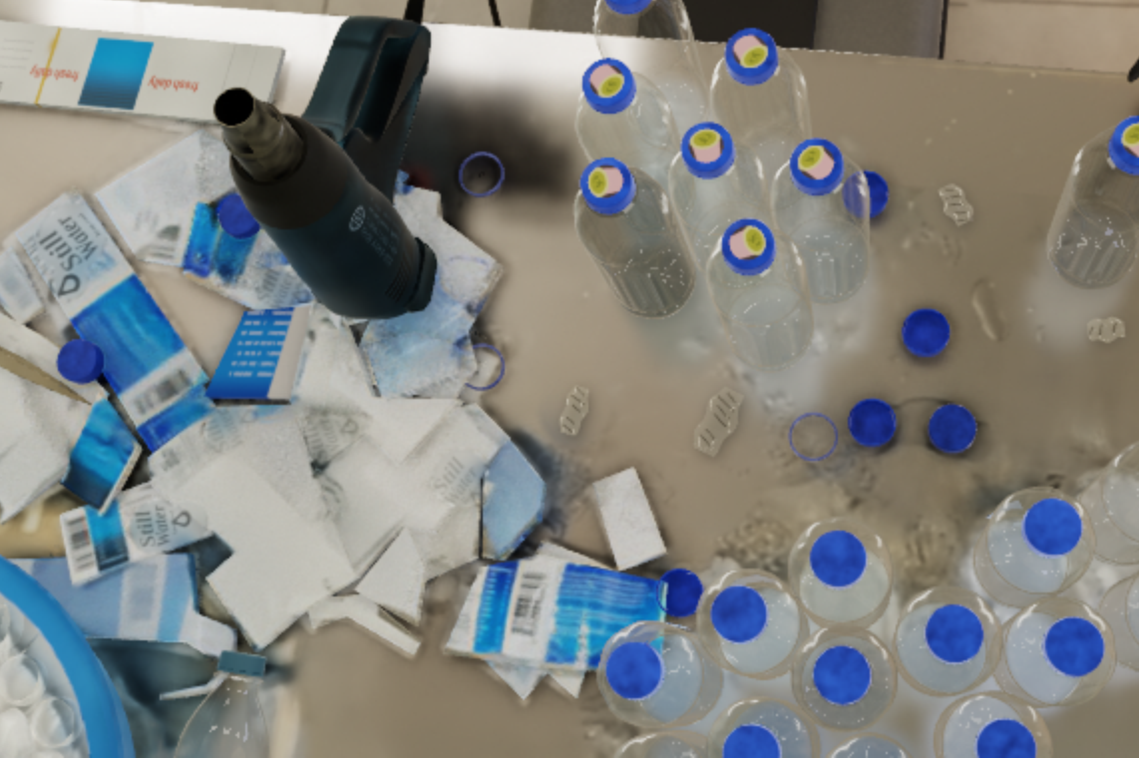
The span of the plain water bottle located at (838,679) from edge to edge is 55 millimetres.
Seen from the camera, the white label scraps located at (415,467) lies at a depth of 1045 millimetres.
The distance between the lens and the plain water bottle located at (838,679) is 792 millimetres.
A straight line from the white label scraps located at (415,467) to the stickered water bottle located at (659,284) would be 206 millimetres long.
